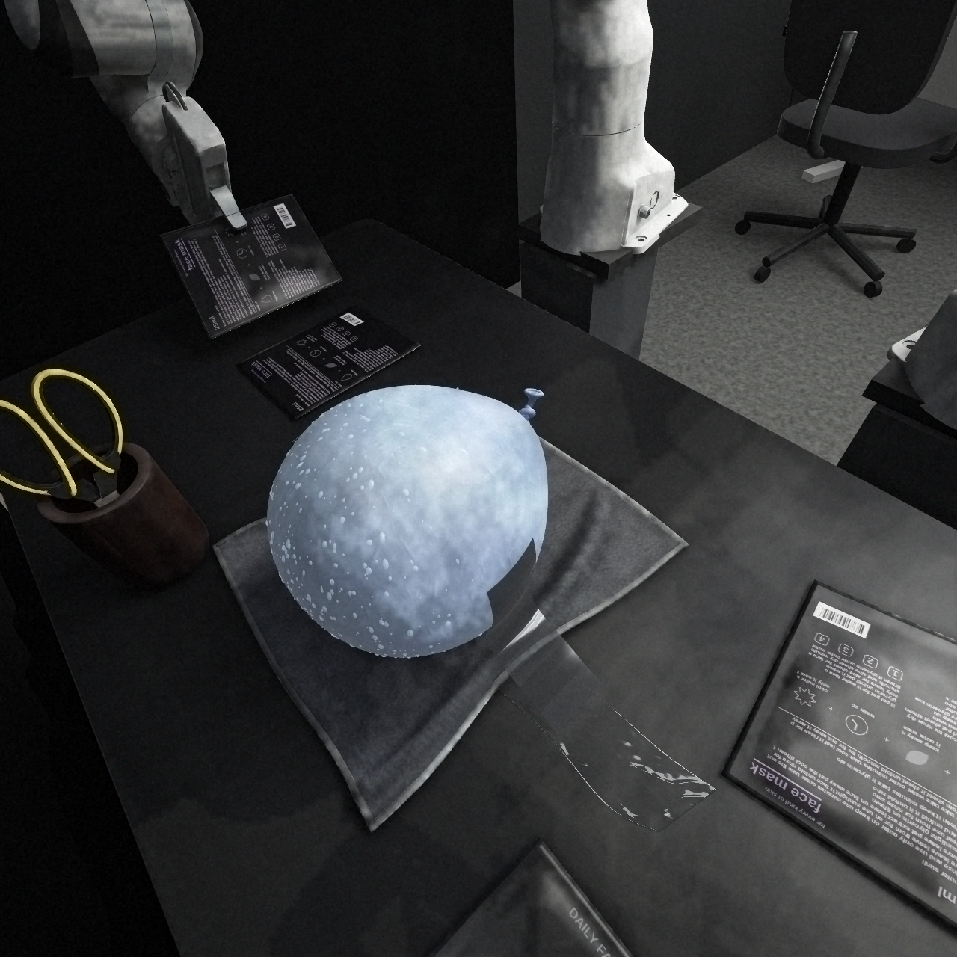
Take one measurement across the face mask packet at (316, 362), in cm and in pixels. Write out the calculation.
Physical span ≈ 17.3 cm
Edges: (265, 392), (385, 322)
Apparent span = √((385 − 265)² + (392 − 322)²) = 139 px
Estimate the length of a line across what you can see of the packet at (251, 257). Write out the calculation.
Physical span ≈ 17.8 cm
Edges: (184, 287), (313, 230)
Apparent span = √((313 − 184)² + (287 − 230)²) = 141 px
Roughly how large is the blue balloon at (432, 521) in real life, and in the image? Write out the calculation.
Physical span ≈ 17.2 cm
Edges: (267, 516), (545, 525)
Apparent span = √((545 − 267)² + (525 − 516)²) = 278 px
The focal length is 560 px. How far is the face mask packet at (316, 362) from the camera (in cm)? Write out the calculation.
Distance = focal length × physical span / apparent span = 560 × 17.3 / 139 = 69.7 cm
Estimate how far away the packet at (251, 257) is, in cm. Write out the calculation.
Distance = focal length × physical span / apparent span = 560 × 17.8 / 141 = 70.7 cm
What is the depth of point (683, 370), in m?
1.832
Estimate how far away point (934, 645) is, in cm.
39.6
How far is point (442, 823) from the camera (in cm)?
35.5
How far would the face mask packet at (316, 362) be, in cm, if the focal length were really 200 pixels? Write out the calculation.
Distance = focal length × physical span / apparent span = 200 × 17.3 / 139 = 24.9 cm
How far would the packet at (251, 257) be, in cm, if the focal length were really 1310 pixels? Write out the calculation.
Distance = focal length × physical span / apparent span = 1310 × 17.8 / 141 = 165.4 cm
